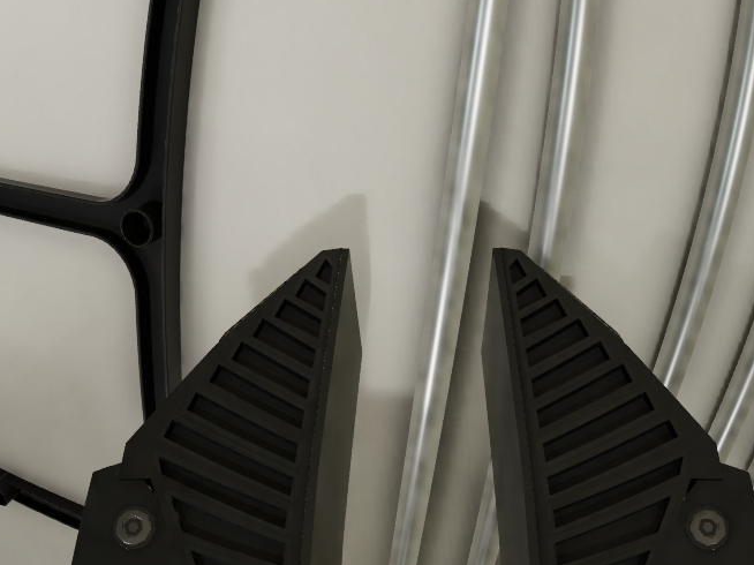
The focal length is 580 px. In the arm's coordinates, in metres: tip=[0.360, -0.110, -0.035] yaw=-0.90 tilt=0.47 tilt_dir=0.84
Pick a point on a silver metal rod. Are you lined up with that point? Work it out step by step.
Silver metal rod: pixel (482, 9)
Where the gripper would land: (437, 239)
Error right in the picture ≈ 0.010 m
Error up in the picture ≈ 0.055 m
Picture right, in the arm's axes = (cos(yaw), sin(yaw)) = (cos(-0.90), sin(-0.90)) = (0.622, -0.783)
Picture up, in the arm's axes = (-sin(yaw), cos(yaw)) = (0.783, 0.622)
Move = error right · picture right + error up · picture up = 0.010 · (0.622, -0.783) + 0.055 · (0.783, 0.622) = (0.049, 0.026) m
Goal = tip + move = (0.360, -0.110) + (0.049, 0.026) = (0.409, -0.084) m
Length of the move = √(0.049² + 0.026²) = 0.055 m
Lined up (within 0.02 m)? 0.055 ≥ 0.02, so no
